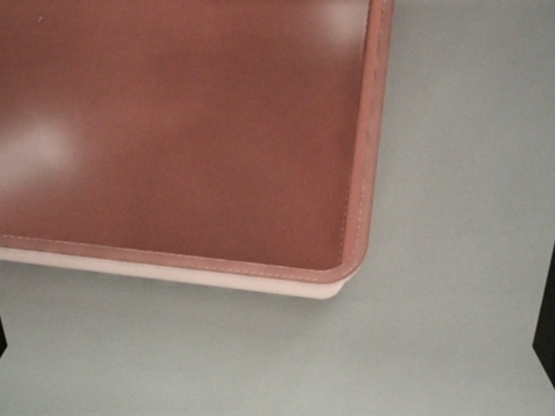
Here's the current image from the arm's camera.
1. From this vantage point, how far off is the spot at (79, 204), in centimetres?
27.9 cm
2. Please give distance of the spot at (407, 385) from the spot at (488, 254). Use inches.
2.4 in
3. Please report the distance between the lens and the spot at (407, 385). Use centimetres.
24.8 cm
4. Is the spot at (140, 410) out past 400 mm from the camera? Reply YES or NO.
NO
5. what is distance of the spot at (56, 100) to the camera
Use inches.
11.5 in
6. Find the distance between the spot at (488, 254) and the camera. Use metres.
0.257 m
